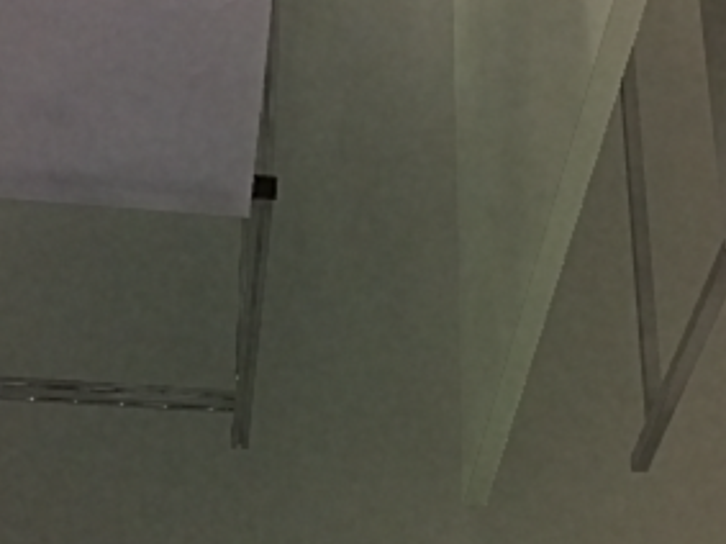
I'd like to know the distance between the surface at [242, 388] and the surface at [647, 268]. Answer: 0.79 meters.
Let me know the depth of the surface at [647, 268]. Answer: 3.65 meters.
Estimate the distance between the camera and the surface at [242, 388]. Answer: 3.36 meters.
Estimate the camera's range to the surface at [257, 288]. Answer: 3.12 meters.
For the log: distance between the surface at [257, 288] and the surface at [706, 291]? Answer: 0.69 meters.
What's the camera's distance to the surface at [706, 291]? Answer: 3.12 meters.
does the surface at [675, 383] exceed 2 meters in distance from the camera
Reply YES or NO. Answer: YES.
